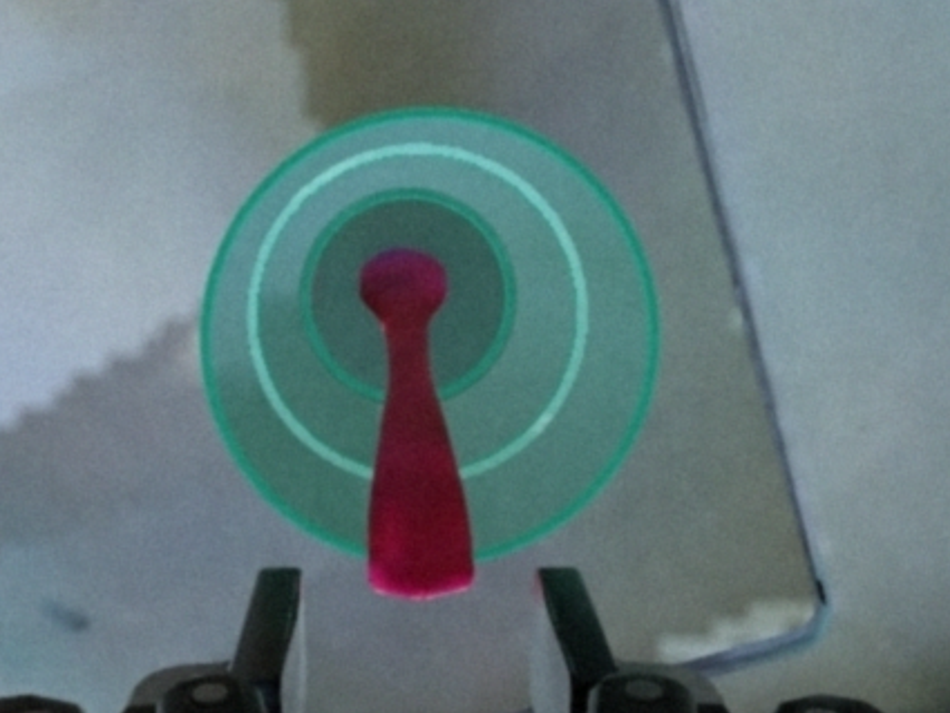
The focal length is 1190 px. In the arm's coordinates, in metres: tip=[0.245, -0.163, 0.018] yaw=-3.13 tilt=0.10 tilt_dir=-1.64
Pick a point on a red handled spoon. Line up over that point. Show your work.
Red handled spoon: at (419, 562)
Going straight down, the gripper lands at: (408, 543)
Gap right in the image ≈ 0.002 m
Gap up in the image ≈ -0.002 m
Image right, in the arm's axes = (cos(yaw), sin(yaw)) = (cos(-3.13), sin(-3.13)) = (-1.000, -0.012)
Image up, in the arm's axes = (-sin(yaw), cos(yaw)) = (0.012, -1.000)
Move = gap right × image right + gap up × image up = 0.002 × (-1.000, -0.012) + (-0.002) × (0.012, -1.000) = (-0.002, 0.002) m
Goal = tip + move = (0.245, -0.163) + (-0.002, 0.002) = (0.243, -0.161) m
Distance to move = √((-0.002)² + 0.002²) = 0.003 m
Lined up already (within 0.02 m)? 0.003 < 0.02, so yes
